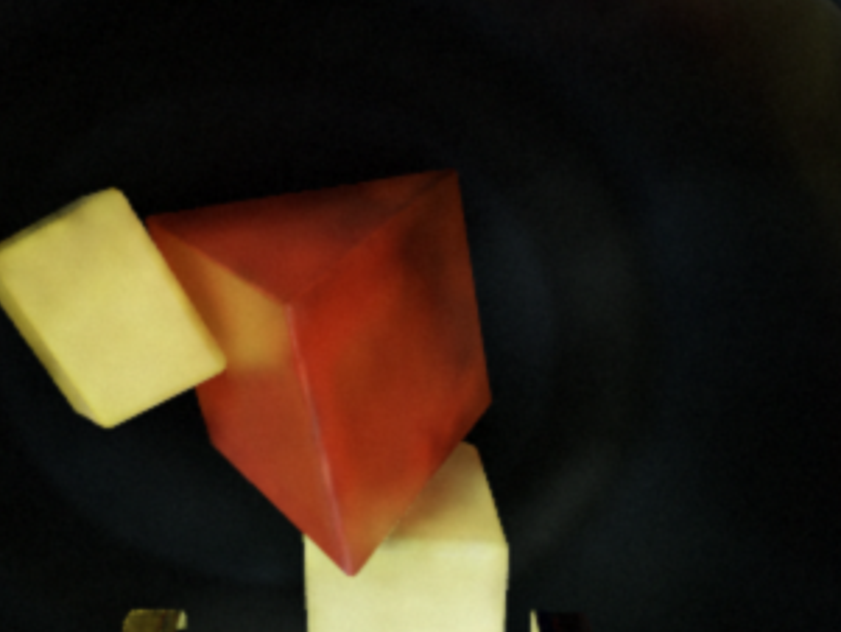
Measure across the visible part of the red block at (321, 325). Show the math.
True span ≈ 5.1 cm
Endpoints: (301, 193), (360, 569)
Span in pixels = √((360 - 301)² + (569 - 193)²) = 381 px
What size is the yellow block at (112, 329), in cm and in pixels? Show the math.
True span ≈ 2.8 cm
Endpoints: (42, 219), (158, 402)
Span in pixels = √((158 - 42)² + (402 - 219)²) = 217 px
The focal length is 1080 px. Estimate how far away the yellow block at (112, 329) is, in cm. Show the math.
Distance = focal length × true span / span in pixels = 1080 × 2.8 / 217 = 13.9 cm
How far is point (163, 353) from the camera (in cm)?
14.4
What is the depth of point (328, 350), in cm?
12.8
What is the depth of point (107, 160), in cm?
15.3
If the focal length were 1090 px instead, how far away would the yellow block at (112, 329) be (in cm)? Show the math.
Distance = focal length × true span / span in pixels = 1090 × 2.8 / 217 = 14.1 cm
